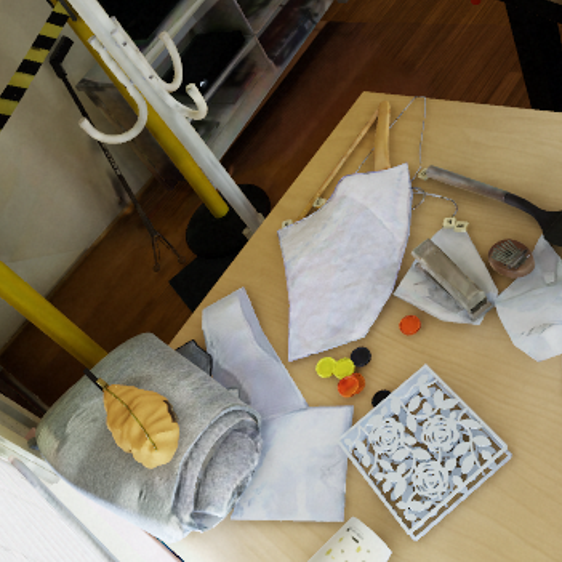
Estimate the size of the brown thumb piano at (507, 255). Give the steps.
Actual size ≈ 6.6 cm
Edge pixels: (495, 243), (527, 275)
Size in the image = sqrt((527 - 495)^2 + (275 - 243)^2) = 45 px
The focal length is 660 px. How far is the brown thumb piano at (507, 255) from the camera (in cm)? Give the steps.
Depth = focal length * actual size / size in the image = 660 * 6.6 / 45 = 96.8 cm
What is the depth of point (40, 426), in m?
1.114
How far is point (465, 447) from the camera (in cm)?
79.8
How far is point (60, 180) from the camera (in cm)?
263.8
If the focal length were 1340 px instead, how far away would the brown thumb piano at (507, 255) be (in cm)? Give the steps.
Depth = focal length * actual size / size in the image = 1340 * 6.6 / 45 = 196.5 cm
